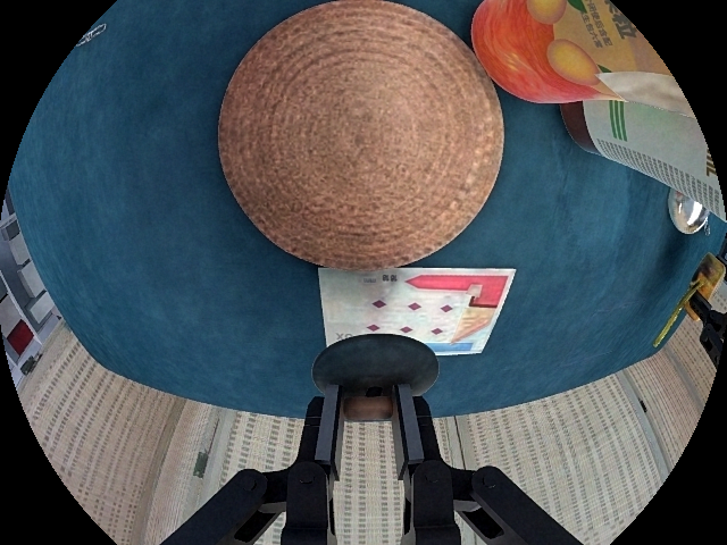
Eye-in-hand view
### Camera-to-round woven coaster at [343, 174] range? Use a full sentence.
The estimated depth of the round woven coaster at [343, 174] from the camera is 12.2cm.

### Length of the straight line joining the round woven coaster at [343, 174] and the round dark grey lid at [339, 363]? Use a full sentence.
The actual distance between the round woven coaster at [343, 174] and the round dark grey lid at [339, 363] is close to 9.1cm.

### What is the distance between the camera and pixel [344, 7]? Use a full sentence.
Pixel [344, 7] has a depth from the camera of 7.2cm.

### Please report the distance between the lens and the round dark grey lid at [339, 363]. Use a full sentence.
From the lens, the round dark grey lid at [339, 363] is about 10.0cm away.

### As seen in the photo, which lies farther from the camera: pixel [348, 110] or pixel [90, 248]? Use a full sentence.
From the camera's viewpoint, the farther of pixel [348, 110] and pixel [90, 248] is pixel [90, 248].

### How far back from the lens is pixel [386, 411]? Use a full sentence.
Pixel [386, 411] appears at a camera distance of 9.5cm.

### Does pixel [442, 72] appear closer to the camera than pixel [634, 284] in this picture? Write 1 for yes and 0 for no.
1

